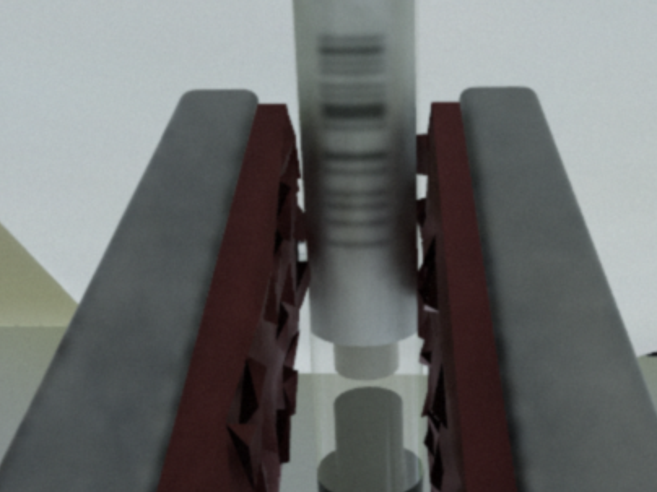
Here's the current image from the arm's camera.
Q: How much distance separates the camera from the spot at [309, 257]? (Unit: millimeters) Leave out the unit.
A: 77
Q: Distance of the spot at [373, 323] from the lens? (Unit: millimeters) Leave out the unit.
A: 77
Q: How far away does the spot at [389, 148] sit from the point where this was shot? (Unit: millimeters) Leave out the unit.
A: 72
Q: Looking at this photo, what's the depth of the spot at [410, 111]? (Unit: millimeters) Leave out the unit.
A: 73
